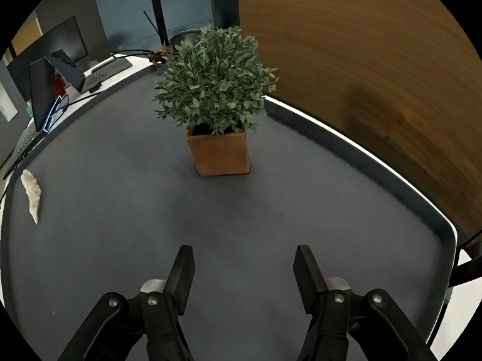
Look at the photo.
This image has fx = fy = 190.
tool-frame planar gripper move to the potted plant seen at (x=216, y=141): Left 2.4 centimetres / up 6.0 centimetres
the potted plant seen at (x=216, y=141) forward offset from fingertips along the tool axis: 7.0 centimetres
sideways offset of point (x=142, y=106) from fingertips: Left 21.6 centimetres
hand lateral shift for point (x=113, y=193): Left 17.6 centimetres
fingertip-to-point (x=166, y=188) distance: 14.2 centimetres
